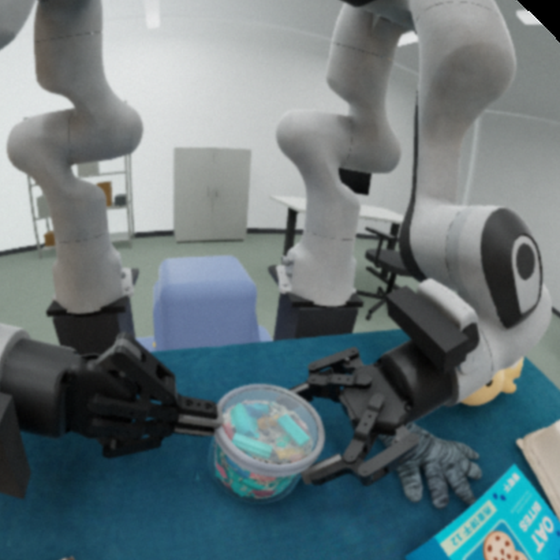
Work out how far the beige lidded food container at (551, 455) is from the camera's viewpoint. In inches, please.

Approx. 10.6 in.

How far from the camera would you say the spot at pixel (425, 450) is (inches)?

Approx. 12.1 in.

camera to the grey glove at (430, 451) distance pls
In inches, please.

Approx. 12.0 in.

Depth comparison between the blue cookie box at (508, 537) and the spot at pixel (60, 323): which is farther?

The spot at pixel (60, 323).

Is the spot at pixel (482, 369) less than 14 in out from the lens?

Yep.

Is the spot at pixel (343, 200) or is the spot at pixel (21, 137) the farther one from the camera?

The spot at pixel (343, 200).

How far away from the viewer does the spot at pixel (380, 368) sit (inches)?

Approx. 11.4 in.

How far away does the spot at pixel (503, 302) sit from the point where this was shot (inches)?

Approx. 9.1 in.

